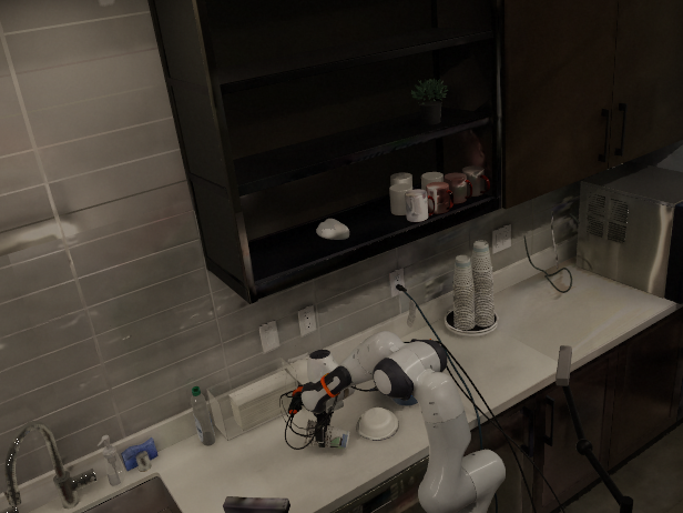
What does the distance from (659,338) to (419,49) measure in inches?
70.57

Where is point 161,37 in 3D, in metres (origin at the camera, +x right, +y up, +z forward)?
(-0.519, 0.631, 1.952)

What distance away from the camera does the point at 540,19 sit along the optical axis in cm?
232.1

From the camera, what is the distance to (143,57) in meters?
1.972

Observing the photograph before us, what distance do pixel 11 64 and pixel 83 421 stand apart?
1.131m

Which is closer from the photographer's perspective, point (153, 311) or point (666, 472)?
point (153, 311)

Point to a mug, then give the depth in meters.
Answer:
(472, 174), 2.497 meters

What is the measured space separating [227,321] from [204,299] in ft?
0.441

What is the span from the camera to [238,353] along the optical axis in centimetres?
248.4

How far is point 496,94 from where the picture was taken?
2337 mm

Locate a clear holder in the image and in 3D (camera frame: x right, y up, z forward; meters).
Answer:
(260,408), at (-0.295, -0.547, 2.449)

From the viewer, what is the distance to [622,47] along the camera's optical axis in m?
2.614

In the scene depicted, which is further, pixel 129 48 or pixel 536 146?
pixel 536 146

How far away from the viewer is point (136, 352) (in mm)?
2252

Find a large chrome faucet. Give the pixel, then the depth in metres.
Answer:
[12,449], 1.918 metres

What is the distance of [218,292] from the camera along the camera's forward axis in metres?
2.357

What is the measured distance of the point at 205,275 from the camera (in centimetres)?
230.8

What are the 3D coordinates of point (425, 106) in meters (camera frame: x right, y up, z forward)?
(0.287, 0.516, 2.326)

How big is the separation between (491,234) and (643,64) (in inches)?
36.29

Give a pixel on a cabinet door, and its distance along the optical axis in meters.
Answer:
[544,158], 2.560 meters

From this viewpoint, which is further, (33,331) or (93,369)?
(93,369)
